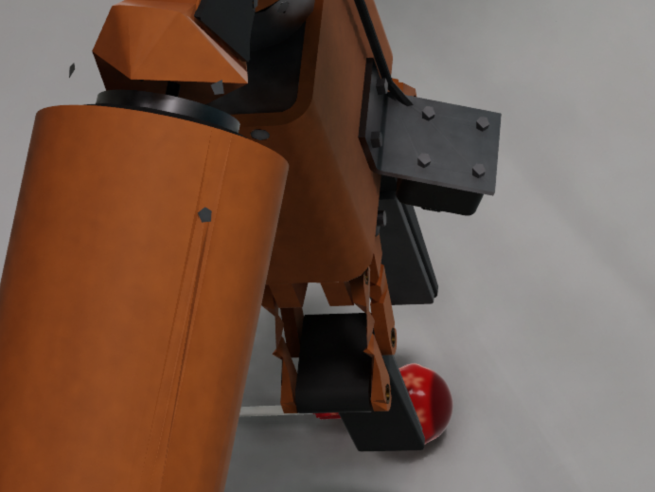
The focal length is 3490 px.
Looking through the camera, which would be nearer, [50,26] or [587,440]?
[587,440]

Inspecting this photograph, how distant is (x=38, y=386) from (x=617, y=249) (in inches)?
17.34

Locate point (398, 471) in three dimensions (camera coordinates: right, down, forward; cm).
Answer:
(2.3, 7.3, 113.6)

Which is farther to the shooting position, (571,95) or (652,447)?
(571,95)

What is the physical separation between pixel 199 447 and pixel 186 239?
4.6 cm

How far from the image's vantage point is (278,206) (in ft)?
2.620

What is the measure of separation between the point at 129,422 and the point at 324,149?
192 millimetres

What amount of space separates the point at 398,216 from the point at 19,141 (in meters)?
0.187

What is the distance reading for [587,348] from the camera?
1.157 m

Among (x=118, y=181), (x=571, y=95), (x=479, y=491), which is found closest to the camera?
(x=118, y=181)

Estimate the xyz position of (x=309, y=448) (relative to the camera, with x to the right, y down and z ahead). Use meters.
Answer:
(-0.006, 0.066, 1.142)

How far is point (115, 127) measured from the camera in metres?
0.777

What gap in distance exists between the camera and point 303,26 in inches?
36.95

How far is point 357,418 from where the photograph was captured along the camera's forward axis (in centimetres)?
107.7

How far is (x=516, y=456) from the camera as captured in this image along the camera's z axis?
3.730 feet

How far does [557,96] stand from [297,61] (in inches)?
11.51

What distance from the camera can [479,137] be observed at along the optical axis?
1.003 meters

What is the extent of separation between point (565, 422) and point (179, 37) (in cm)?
38.9

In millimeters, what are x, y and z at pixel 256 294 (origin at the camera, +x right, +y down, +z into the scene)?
(-16, 11, 791)

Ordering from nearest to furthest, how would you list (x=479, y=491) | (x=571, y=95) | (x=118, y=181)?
(x=118, y=181) → (x=479, y=491) → (x=571, y=95)

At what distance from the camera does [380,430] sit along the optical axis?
1.084 meters

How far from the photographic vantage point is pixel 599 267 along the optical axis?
1.174 meters

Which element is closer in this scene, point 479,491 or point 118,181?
point 118,181
